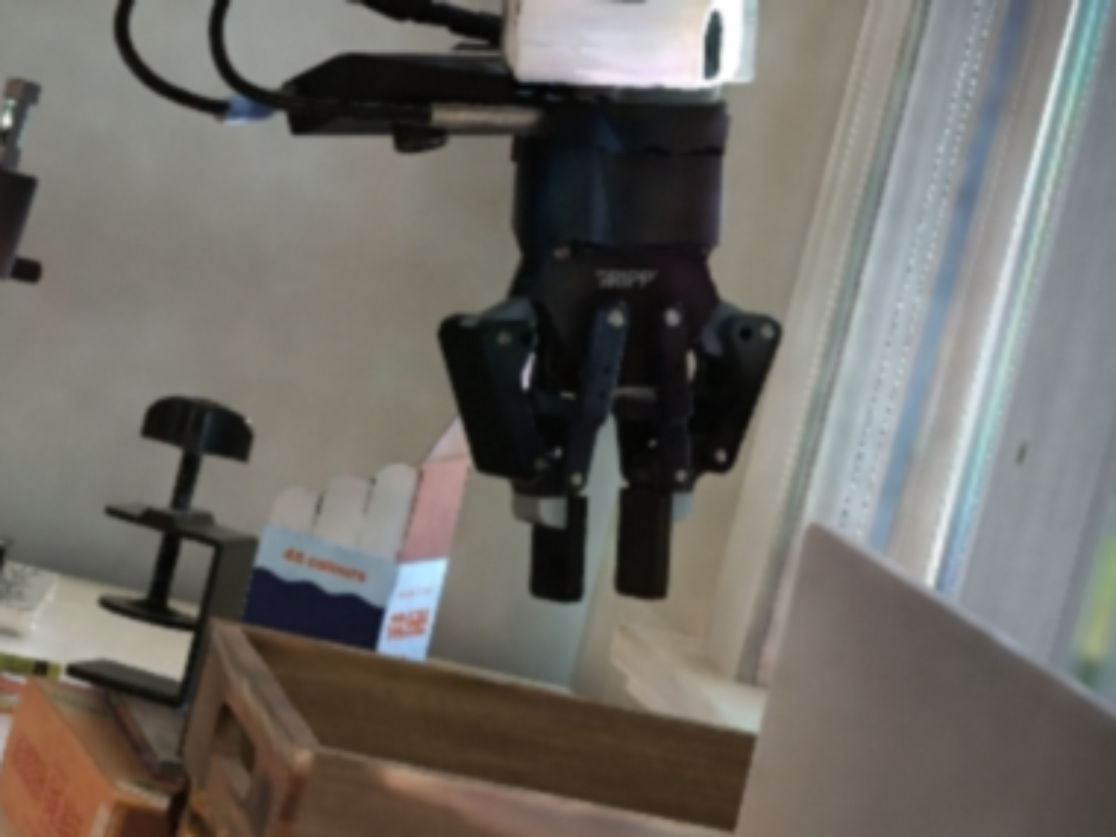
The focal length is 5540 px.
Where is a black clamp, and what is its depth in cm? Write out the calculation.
Location: (183, 424)
Edges: (138, 698), (212, 402)
Span in the image = √((212 - 138)² + (698 - 402)²) = 305 px
Real span ≈ 12.1 cm
Distance = focal length · real span / span in the image = 5540 · 12.1 / 305 = 219.8 cm
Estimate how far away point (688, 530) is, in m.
2.848
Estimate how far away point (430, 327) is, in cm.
299.3
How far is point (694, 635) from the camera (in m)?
2.789
